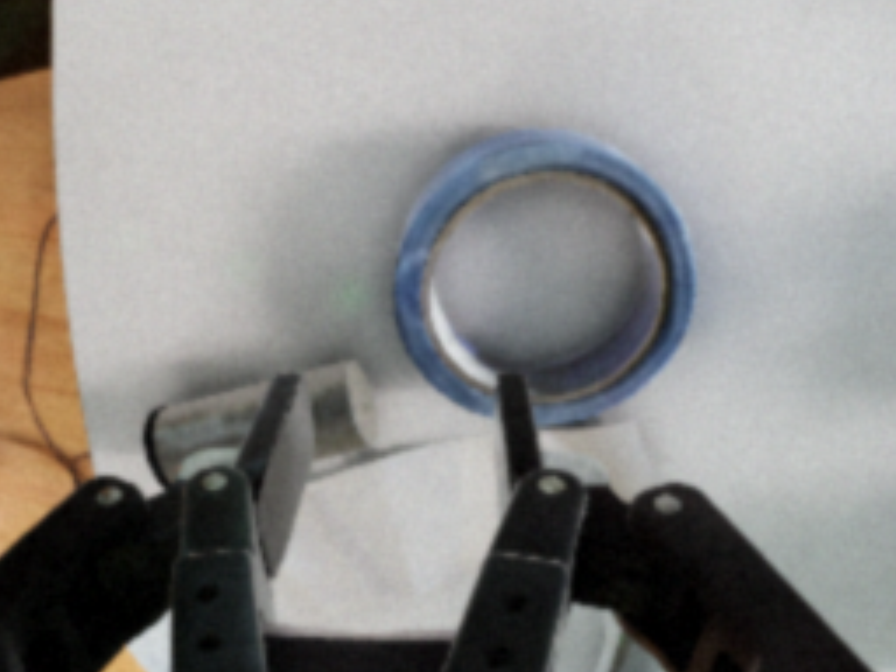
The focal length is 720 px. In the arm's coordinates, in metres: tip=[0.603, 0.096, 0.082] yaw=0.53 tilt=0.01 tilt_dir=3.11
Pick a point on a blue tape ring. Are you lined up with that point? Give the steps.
Blue tape ring: at (610, 369)
Where the gripper would land: (417, 288)
Gap right in the image: about 0.064 m
Gap up in the image: about -0.032 m
Image right, in the arm's axes = (cos(yaw), sin(yaw)) = (cos(0.53), sin(0.53)) = (0.863, 0.506)
Image up, in the arm's axes = (-sin(yaw), cos(yaw)) = (-0.506, 0.863)
Move = gap right * image right + gap up * image up = 0.064 * (0.863, 0.506) + (-0.032) * (-0.506, 0.863) = (0.071, 0.005) m
New position = tip + move = (0.603, 0.096) + (0.071, 0.005) = (0.674, 0.101) m
Distance to move = sqrt(0.071^2 + 0.005^2) = 0.071 m
Lined up (within 0.02 m)? 0.071 >= 0.02, so no
